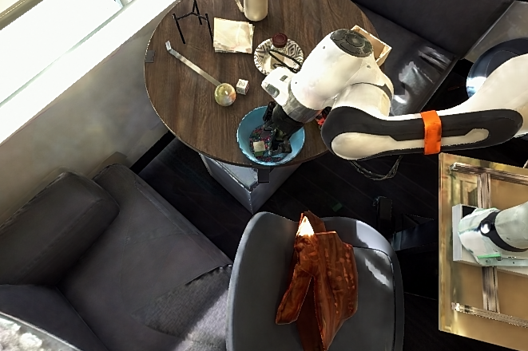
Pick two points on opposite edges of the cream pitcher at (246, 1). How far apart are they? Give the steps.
Physical size ≈ 10.8 cm
Endpoints: (235, 1), (267, 2)
Size in pixels = sqrt((267 - 235)^2 + (2 - 1)^2) = 32 px
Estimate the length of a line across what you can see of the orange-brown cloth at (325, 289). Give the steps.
Physical size ≈ 31.3 cm
Endpoints: (286, 280), (357, 297)
Size in pixels = sqrt((357 - 286)^2 + (297 - 280)^2) = 73 px
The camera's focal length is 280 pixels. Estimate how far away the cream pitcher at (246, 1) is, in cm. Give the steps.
Depth = focal length * physical size / size in pixels = 280 * 10.8 / 32 = 94.5 cm
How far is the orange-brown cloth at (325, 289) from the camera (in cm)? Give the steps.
Depth = focal length * physical size / size in pixels = 280 * 31.3 / 73 = 120.1 cm
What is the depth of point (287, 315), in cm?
107.5
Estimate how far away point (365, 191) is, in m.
1.790
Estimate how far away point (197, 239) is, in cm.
139.1
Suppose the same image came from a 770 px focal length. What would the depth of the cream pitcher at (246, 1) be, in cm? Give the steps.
Depth = focal length * physical size / size in pixels = 770 * 10.8 / 32 = 259.9 cm
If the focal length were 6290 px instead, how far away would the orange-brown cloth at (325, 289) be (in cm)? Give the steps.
Depth = focal length * physical size / size in pixels = 6290 * 31.3 / 73 = 2696.9 cm
